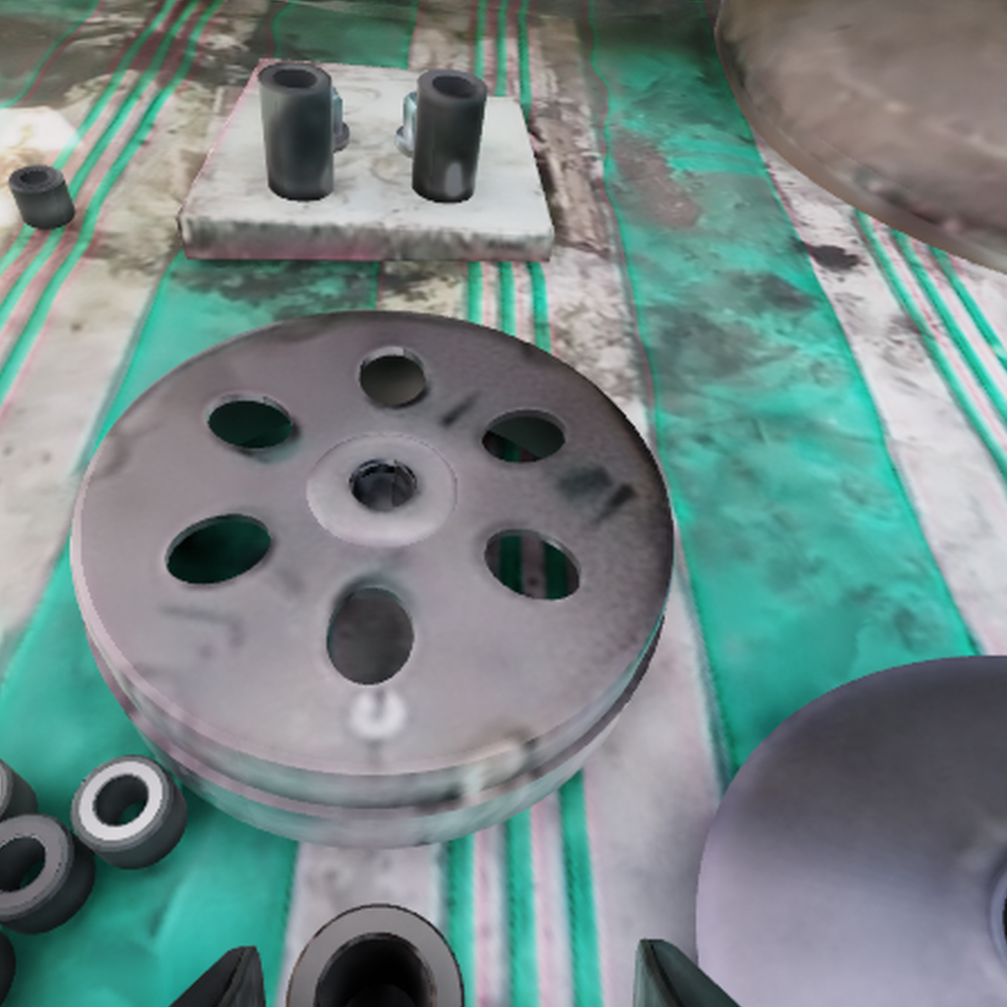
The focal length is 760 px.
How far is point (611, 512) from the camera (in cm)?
17.0
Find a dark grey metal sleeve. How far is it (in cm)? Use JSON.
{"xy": [408, 947], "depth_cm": 10.6}
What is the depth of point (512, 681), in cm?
14.4
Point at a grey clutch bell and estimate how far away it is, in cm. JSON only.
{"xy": [471, 740], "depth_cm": 13.6}
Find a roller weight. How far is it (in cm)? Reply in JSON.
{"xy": [111, 796], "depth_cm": 15.2}
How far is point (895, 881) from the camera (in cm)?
12.6
